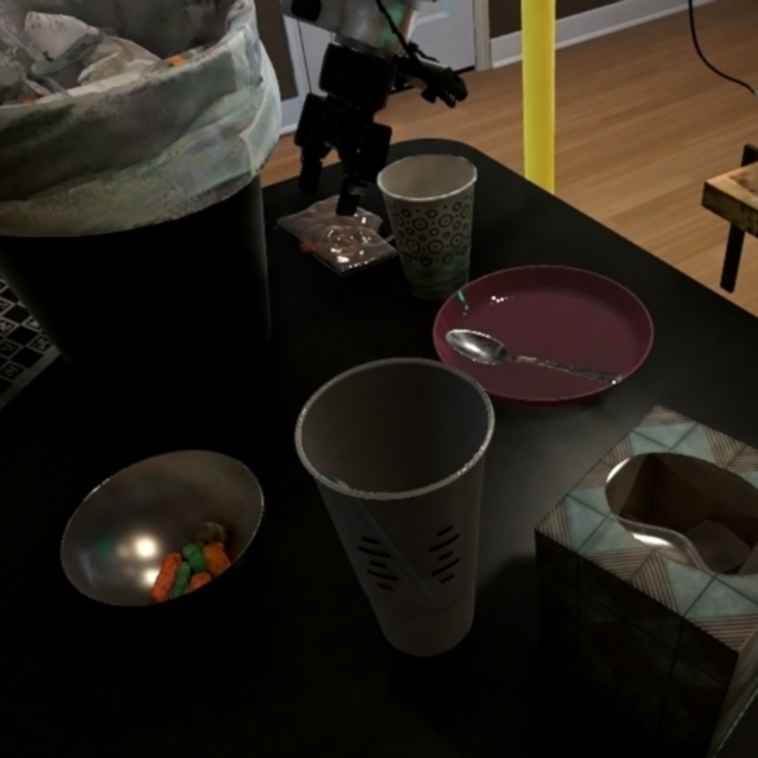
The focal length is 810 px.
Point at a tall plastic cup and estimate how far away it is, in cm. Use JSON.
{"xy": [409, 525], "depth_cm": 38.5}
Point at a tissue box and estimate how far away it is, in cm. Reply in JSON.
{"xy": [600, 621], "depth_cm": 40.8}
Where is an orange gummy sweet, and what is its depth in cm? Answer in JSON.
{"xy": [167, 579], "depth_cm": 53.7}
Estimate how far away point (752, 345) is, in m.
0.700
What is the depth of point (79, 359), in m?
0.645
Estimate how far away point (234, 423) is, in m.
0.660
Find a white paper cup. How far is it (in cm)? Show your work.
Location: (425, 223)
Edge pixels: (395, 238), (472, 214)
Apparent size = sqrt((472 - 395)**2 + (238 - 214)**2) = 81 px
Actual size ~ 7.3 cm
Depth = focal length * actual size / apparent size = 810 * 7.3 / 81 = 73.0 cm
